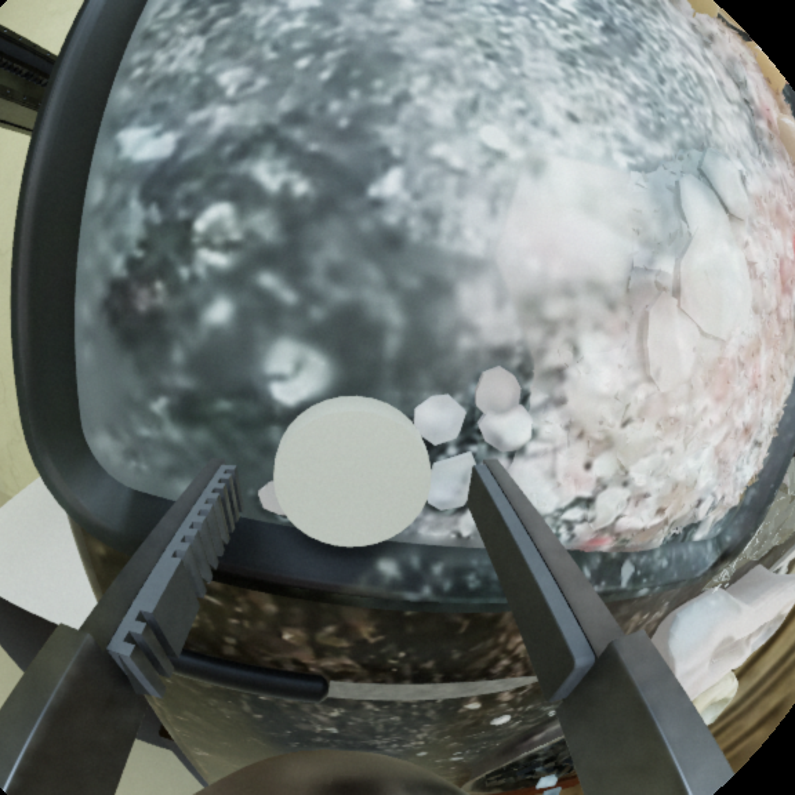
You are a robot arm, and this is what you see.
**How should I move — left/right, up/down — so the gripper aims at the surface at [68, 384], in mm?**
Left by 87mm, up by 23mm

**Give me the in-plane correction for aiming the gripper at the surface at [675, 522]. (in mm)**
Right by 129mm, down by 34mm

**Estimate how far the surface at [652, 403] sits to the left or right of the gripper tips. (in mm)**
Right by 90mm

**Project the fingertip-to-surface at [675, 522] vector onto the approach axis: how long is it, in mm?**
9mm

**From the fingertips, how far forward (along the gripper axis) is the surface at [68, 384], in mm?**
10mm

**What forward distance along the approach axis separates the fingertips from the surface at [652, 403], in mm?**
8mm

